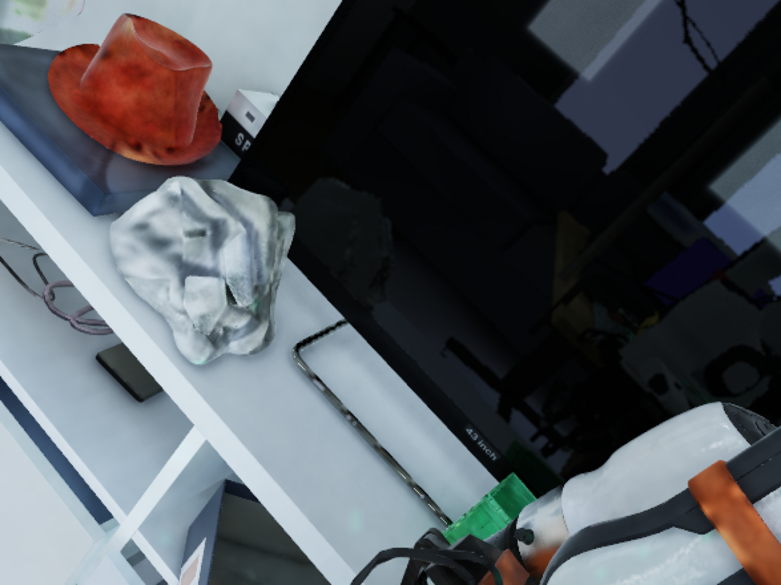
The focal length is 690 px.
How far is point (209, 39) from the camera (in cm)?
113.0
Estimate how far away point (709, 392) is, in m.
0.709
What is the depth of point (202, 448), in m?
0.726
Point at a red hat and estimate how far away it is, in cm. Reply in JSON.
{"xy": [149, 103], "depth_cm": 85.7}
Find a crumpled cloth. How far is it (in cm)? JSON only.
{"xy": [233, 233], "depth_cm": 71.8}
